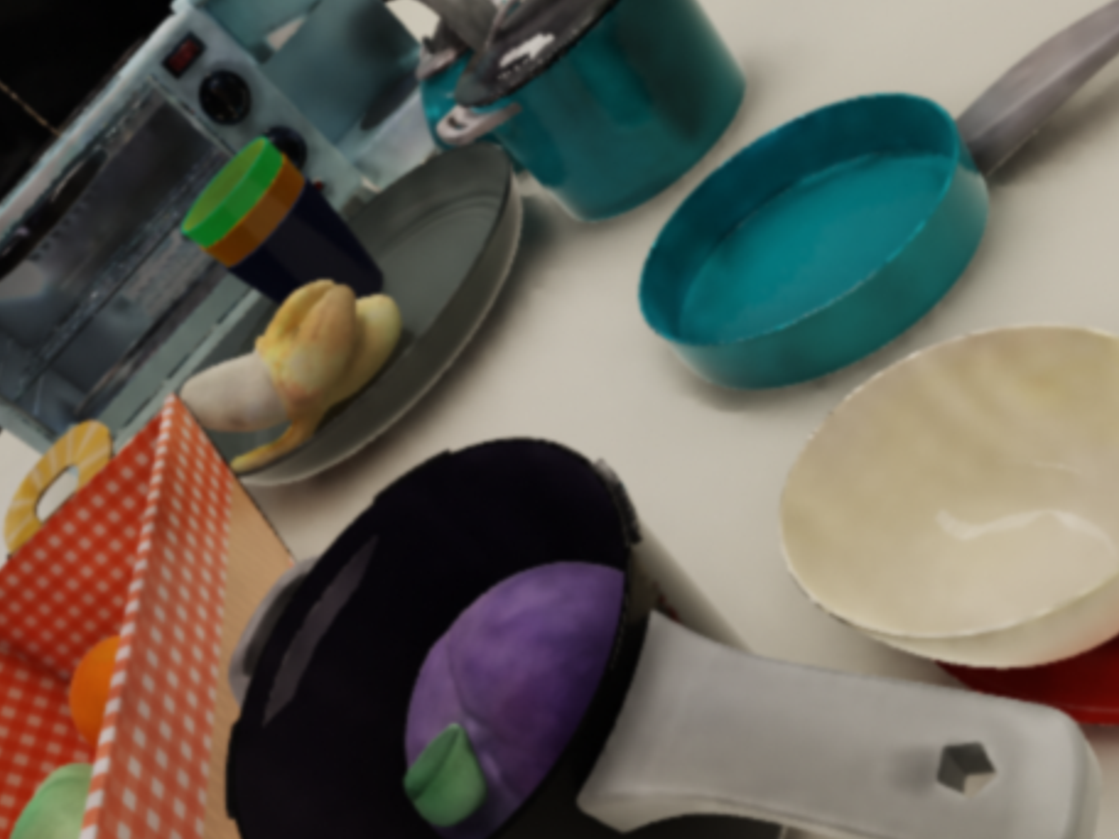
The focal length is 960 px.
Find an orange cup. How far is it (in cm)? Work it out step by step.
Pixel: (263, 212)
Edge pixels: (218, 261), (298, 169)
Size in the image = √((298 - 218)² + (261 - 169)²) = 122 px
Real size ≈ 7.4 cm
Distance = focal length · real size / size in the image = 960 · 7.4 / 122 = 58.2 cm
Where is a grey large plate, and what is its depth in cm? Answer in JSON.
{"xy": [469, 187], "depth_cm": 60.4}
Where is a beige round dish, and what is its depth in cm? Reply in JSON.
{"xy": [1017, 479], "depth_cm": 22.4}
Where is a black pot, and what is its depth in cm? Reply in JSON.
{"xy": [700, 783], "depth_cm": 15.5}
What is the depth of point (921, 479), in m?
0.233
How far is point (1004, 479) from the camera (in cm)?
22.5
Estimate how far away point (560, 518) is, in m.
0.260
